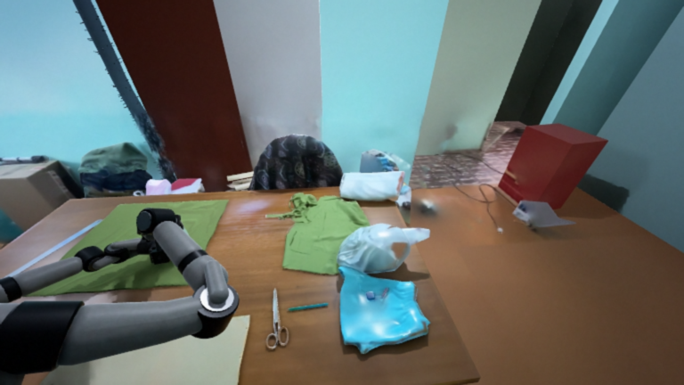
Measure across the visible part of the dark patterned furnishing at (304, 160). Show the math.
True size ≈ 41.8 cm
Opposite edges: (257, 162), (336, 159)
Size in the image = sqrt((336 - 257)^2 + (162 - 159)^2) = 79 px
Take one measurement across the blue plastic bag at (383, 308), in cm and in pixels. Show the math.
True size ≈ 23.9 cm
Opposite edges: (340, 310), (419, 307)
Size in the image = sqrt((419 - 340)^2 + (310 - 307)^2) = 79 px
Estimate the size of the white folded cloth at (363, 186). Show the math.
True size ≈ 31.4 cm
Opposite edges: (340, 186), (402, 186)
Size in the image = 402 - 340 = 62 px
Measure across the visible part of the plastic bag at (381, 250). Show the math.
True size ≈ 17.0 cm
Opposite edges: (379, 272), (385, 223)
Size in the image = sqrt((385 - 379)^2 + (272 - 223)^2) = 49 px
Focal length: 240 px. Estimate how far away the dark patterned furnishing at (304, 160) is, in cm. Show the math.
Distance from the camera = focal length * true size / size in the image = 240 * 41.8 / 79 = 127.0 cm
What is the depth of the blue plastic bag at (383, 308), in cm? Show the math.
Distance from the camera = focal length * true size / size in the image = 240 * 23.9 / 79 = 72.6 cm
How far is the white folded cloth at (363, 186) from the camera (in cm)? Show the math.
Distance from the camera = focal length * true size / size in the image = 240 * 31.4 / 62 = 121.5 cm
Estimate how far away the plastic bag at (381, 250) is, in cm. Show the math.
Distance from the camera = focal length * true size / size in the image = 240 * 17.0 / 49 = 83.3 cm
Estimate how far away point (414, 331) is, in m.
0.65
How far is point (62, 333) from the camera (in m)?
0.32
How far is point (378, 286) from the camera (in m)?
0.78
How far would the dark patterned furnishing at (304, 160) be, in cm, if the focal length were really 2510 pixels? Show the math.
Distance from the camera = focal length * true size / size in the image = 2510 * 41.8 / 79 = 1328.1 cm
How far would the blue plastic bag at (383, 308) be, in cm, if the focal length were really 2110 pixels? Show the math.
Distance from the camera = focal length * true size / size in the image = 2110 * 23.9 / 79 = 638.3 cm
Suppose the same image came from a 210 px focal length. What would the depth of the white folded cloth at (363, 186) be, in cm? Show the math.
Distance from the camera = focal length * true size / size in the image = 210 * 31.4 / 62 = 106.4 cm
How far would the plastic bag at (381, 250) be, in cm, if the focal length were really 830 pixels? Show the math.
Distance from the camera = focal length * true size / size in the image = 830 * 17.0 / 49 = 288.0 cm
